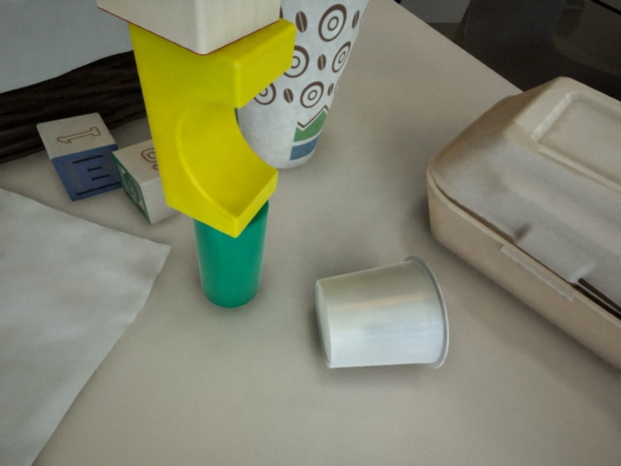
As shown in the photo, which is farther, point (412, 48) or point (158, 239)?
point (412, 48)

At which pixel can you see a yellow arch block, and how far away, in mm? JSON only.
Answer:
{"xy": [226, 200], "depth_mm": 114}

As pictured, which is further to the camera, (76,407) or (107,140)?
(107,140)

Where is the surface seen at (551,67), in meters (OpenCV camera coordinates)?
(0.834, -0.571, 1.213)

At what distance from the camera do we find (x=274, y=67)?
0.089 metres

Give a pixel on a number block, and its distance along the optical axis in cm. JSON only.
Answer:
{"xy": [73, 137], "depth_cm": 17.9}

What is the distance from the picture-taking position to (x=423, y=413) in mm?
153

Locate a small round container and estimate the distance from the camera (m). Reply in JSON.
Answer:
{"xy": [394, 329], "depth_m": 0.134}

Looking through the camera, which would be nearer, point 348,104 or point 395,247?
point 395,247

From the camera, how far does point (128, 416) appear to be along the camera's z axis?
0.441 ft

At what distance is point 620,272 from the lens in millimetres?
139

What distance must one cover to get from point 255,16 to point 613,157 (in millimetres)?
182

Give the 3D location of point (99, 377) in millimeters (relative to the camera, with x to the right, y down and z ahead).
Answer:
(-84, 58, 141)

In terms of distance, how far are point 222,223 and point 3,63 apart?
0.467 ft

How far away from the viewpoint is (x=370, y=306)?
0.136 m

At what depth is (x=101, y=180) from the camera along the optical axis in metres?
0.192

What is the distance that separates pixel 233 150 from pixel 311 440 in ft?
0.379

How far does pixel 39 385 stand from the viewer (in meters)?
0.133

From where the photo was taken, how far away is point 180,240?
0.616 ft

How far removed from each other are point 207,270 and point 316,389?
0.228 ft
